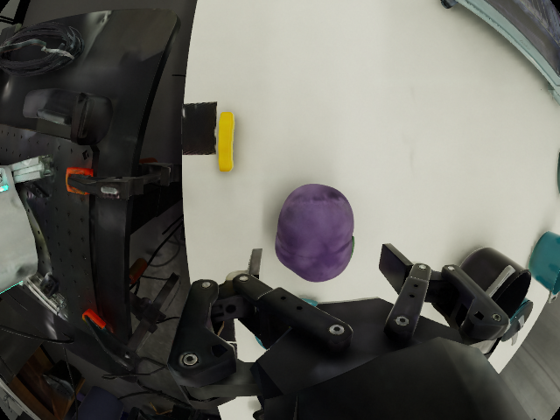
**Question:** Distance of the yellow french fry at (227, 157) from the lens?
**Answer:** 200 mm

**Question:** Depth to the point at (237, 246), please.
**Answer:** 238 mm

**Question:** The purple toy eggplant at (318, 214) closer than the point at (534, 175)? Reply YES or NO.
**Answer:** YES

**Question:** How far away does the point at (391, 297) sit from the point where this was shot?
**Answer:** 265 mm

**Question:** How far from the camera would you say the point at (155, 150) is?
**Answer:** 944 mm

